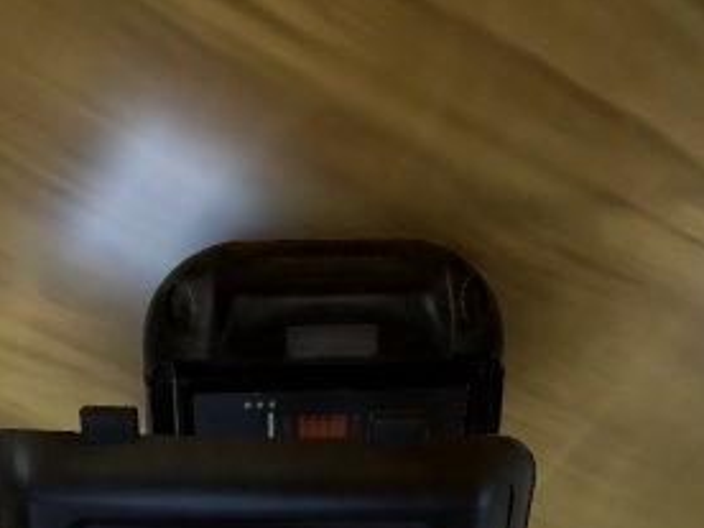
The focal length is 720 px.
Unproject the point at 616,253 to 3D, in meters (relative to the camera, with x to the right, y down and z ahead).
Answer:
(0.053, -0.002, 0.154)

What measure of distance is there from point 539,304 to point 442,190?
34 mm

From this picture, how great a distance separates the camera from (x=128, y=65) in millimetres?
127

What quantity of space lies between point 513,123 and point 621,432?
0.08m

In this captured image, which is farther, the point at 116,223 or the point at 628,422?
the point at 628,422

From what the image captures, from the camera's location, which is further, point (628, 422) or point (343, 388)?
point (628, 422)

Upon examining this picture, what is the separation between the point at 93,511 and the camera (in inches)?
2.88

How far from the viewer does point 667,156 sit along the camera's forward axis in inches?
5.80

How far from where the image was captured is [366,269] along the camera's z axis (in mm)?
127

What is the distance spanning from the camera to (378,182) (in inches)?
5.56

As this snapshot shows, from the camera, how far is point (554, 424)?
0.550 ft

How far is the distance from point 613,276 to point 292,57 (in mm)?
80

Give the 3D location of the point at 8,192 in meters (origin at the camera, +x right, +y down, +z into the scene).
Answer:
(-0.066, -0.014, 0.132)

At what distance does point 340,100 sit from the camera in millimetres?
134

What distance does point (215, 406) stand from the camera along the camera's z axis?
0.427ft

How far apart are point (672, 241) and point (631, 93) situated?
0.03 metres
